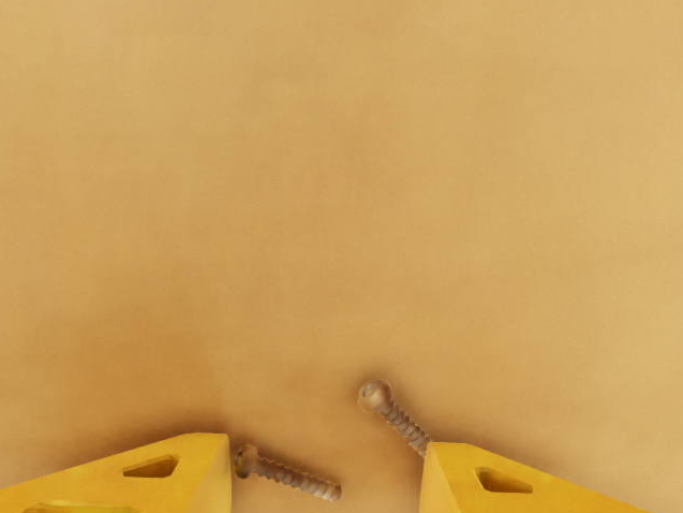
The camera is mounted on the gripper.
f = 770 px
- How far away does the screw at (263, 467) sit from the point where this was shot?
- 9.4 centimeters
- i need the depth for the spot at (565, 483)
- 8.0 centimeters
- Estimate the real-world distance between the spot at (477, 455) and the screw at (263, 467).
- 2.6 centimeters
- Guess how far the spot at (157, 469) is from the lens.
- 8.3 centimeters
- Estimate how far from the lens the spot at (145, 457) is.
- 8.3 centimeters
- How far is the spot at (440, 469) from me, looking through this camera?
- 8.4 centimeters
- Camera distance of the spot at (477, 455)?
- 8.7 centimeters
